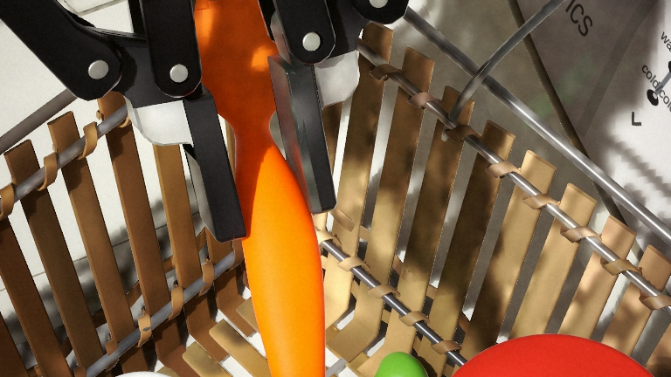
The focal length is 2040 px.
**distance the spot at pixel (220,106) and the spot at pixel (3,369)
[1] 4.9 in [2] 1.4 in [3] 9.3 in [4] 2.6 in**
[1] 4.9 in

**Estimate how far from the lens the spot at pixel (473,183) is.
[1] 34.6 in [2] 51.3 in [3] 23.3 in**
[3] 23.3 in

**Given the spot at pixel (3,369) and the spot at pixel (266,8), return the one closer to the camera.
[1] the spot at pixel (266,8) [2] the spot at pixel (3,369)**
[1] the spot at pixel (266,8)

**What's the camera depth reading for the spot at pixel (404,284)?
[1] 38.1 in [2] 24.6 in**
[2] 24.6 in

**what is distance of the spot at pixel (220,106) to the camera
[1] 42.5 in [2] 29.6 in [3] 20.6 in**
[3] 20.6 in

